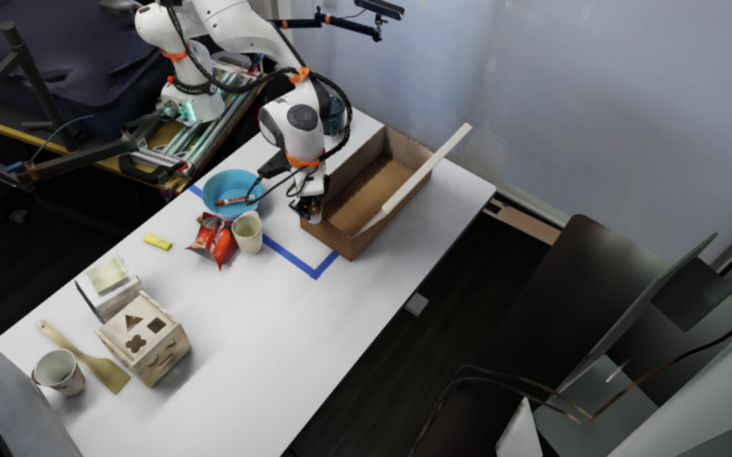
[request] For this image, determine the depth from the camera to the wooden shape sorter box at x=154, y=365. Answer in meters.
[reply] 1.34 m
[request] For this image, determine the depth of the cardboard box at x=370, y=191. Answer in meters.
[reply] 1.78 m
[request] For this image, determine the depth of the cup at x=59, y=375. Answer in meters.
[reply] 1.36 m
